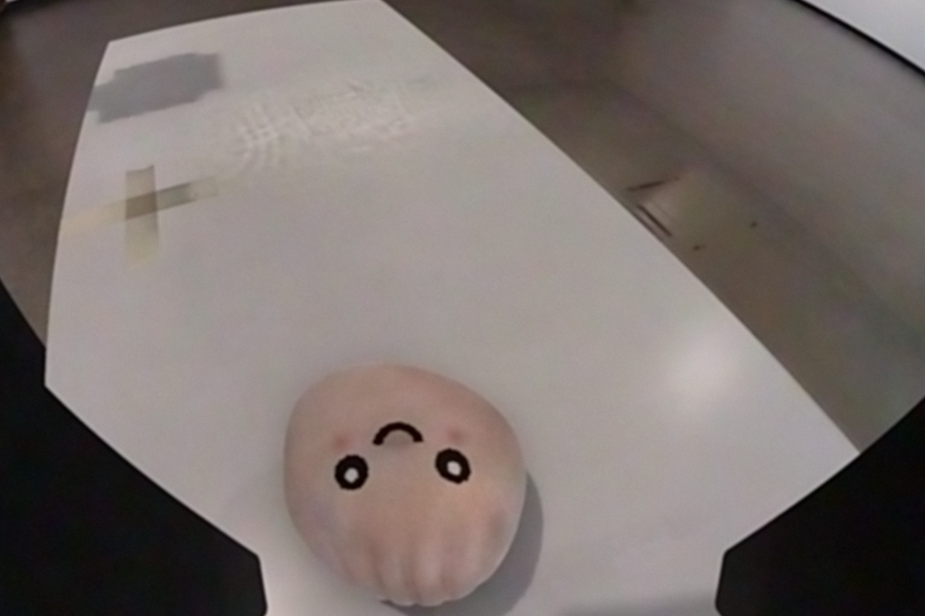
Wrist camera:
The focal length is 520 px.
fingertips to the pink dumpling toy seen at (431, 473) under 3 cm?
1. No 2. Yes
1
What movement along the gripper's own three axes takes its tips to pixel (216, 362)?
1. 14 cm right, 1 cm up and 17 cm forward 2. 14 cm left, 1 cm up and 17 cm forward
2
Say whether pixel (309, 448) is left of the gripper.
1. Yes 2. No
1
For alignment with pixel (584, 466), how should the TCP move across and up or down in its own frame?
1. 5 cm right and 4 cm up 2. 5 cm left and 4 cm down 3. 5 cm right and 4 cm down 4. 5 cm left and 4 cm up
3
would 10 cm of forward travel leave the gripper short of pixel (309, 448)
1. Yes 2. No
2
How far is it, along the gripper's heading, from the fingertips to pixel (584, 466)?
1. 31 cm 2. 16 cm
2
